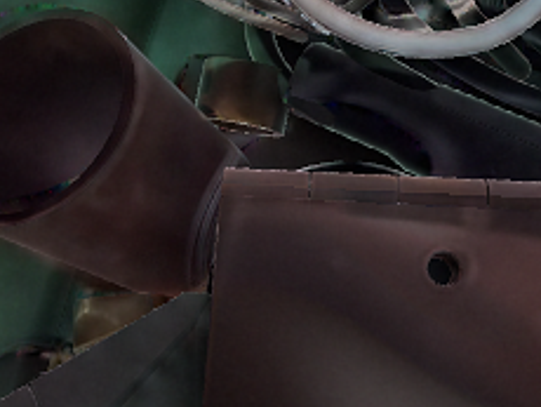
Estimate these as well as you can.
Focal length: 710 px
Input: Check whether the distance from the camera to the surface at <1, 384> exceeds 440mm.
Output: no
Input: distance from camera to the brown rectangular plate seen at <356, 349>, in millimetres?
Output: About 103mm from the camera.
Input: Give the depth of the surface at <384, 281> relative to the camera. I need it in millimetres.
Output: I'd say 104mm.
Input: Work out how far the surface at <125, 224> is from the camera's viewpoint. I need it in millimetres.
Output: Depth: 146mm.
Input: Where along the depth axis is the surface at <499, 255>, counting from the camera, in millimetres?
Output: It's about 104mm away.
